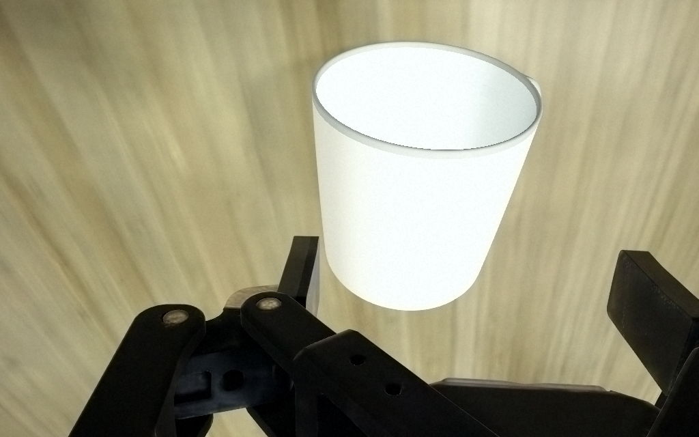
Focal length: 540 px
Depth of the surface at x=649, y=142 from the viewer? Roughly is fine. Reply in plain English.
Maybe 25 centimeters.
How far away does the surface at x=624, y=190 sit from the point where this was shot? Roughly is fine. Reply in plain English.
27 centimeters from the camera.
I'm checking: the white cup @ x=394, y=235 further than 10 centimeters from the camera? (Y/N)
Y
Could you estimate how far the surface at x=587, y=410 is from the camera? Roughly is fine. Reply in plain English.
9 centimeters.
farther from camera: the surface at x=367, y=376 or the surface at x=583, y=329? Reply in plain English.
It's the surface at x=583, y=329.
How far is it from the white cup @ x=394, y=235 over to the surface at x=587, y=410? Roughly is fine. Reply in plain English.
About 9 centimeters, straight-line.
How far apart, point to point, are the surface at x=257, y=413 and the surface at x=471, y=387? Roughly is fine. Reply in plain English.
Estimated: 5 centimeters.
